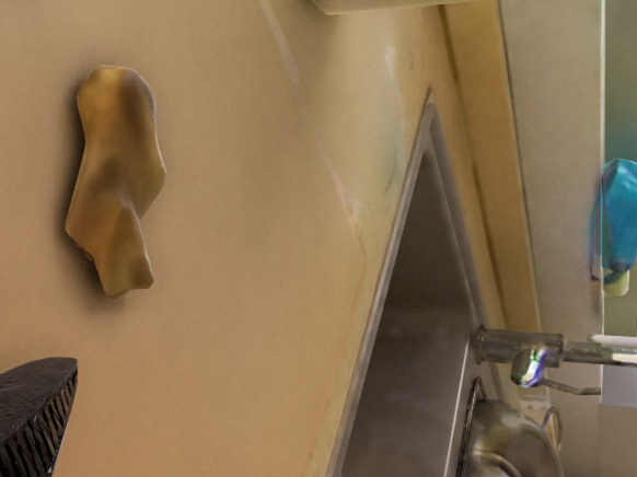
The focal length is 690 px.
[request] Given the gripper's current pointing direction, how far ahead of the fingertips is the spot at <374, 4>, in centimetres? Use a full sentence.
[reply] In the gripper's forward direction, the gap from the tips to the spot at <374, 4> measures 18.9 cm.
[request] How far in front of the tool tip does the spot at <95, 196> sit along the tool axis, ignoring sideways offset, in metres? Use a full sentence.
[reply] Only counting the approach direction, the spot at <95, 196> is forward of the fingertip plane by 0.019 m.
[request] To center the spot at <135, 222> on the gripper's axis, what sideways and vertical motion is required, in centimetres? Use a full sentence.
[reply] The sideways and vertical offset from the gripper's axis to the spot at <135, 222> is 0.2 cm right and 1.6 cm down.
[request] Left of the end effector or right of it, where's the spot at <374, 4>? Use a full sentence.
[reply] To line up with the spot at <374, 4>, the gripper must shift right.
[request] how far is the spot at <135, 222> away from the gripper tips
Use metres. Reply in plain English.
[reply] Straight-line range from the fingertips to the spot at <135, 222>: 0.033 m.
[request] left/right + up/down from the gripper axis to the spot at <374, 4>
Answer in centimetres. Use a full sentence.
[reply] In the gripper frame, pointing the fingers straight at the spot at <374, 4> calls for a shift of 7.1 cm right and 8.9 cm up.
